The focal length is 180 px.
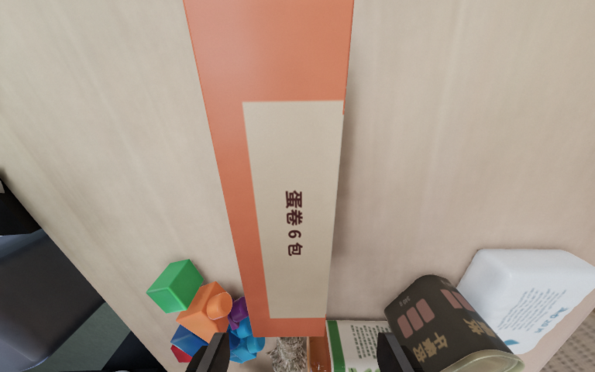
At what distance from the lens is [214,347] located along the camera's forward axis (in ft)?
0.293

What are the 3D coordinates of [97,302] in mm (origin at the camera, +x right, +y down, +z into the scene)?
(-429, 250, 377)

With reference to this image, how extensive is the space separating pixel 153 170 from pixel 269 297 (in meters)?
0.162

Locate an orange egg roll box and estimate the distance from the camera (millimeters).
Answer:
(276, 111), 73 millimeters

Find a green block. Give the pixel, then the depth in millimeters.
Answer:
[181, 286], 199 millimeters

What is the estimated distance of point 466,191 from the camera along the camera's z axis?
179 mm

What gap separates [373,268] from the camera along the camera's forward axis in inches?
8.82

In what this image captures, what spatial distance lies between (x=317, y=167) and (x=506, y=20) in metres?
0.182

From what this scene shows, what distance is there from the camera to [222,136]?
77 mm

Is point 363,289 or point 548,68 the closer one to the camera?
point 548,68

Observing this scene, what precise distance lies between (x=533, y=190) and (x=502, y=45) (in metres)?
0.147

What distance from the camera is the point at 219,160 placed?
0.081 m

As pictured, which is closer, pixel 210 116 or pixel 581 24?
pixel 210 116

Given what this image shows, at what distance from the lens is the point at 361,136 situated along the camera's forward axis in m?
0.158

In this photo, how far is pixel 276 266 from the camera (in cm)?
11.0

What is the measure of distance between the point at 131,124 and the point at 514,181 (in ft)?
1.203

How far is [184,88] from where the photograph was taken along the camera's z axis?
14.4 cm

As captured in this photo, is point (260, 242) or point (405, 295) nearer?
point (260, 242)

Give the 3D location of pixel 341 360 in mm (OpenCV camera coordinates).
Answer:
(54, 216, 218)
